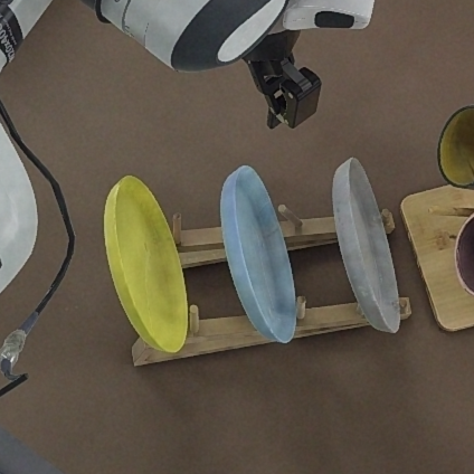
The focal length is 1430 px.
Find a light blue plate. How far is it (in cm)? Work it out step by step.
Position in the image: (263, 306)
Edges: (236, 170), (279, 341)
Apparent size = sqrt((279 - 236)^2 + (341 - 170)^2) = 176 px
Physical size: about 17.5 cm
Depth = focal length * physical size / apparent size = 1430 * 17.5 / 176 = 142.2 cm
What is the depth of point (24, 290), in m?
1.60
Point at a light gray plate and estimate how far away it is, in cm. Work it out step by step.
Position in the image: (358, 202)
Edges: (343, 163), (385, 330)
Apparent size = sqrt((385 - 343)^2 + (330 - 163)^2) = 172 px
Physical size: about 17.2 cm
Depth = focal length * physical size / apparent size = 1430 * 17.2 / 172 = 143.0 cm
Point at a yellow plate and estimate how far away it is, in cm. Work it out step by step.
Position in the image: (141, 271)
Edges: (123, 177), (166, 351)
Apparent size = sqrt((166 - 123)^2 + (351 - 177)^2) = 179 px
Physical size: about 17.9 cm
Depth = focal length * physical size / apparent size = 1430 * 17.9 / 179 = 143.0 cm
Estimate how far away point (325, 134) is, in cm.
161.4
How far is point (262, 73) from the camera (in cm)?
120.2
